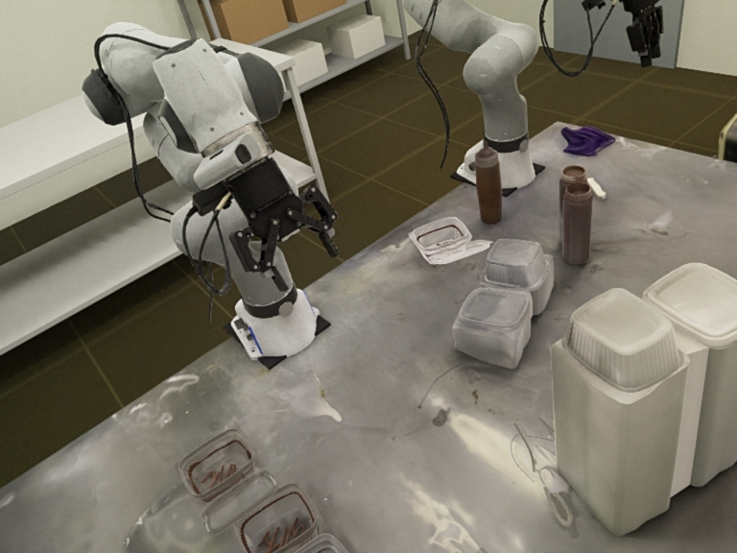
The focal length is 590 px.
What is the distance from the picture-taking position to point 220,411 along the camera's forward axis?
1196 millimetres

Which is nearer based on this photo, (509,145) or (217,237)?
(217,237)

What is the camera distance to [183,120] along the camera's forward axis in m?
0.765

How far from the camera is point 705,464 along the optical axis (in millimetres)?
851

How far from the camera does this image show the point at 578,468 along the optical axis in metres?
0.861

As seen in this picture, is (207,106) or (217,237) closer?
(207,106)

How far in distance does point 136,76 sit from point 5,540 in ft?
2.769

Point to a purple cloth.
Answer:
(595, 141)

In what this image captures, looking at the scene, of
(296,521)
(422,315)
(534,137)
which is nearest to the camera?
(296,521)

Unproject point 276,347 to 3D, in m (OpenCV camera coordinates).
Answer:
(-0.195, 0.150, 1.266)

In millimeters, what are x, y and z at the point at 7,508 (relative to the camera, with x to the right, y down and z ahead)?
(-676, 434, 1113)

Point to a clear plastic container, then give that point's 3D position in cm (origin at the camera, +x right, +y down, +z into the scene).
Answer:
[493, 314], at (23.9, 7.2, 113.4)

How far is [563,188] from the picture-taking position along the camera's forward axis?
4.208 feet

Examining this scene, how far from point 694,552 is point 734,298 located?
36.5cm

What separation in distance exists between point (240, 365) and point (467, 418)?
20.09 inches

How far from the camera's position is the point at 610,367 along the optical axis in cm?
68.6

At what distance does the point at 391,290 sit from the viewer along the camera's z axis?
4.536ft

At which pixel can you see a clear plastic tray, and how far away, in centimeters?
[431,236], 147.5 centimeters

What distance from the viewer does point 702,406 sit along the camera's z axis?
77.1cm

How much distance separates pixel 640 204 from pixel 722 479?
29.32 inches
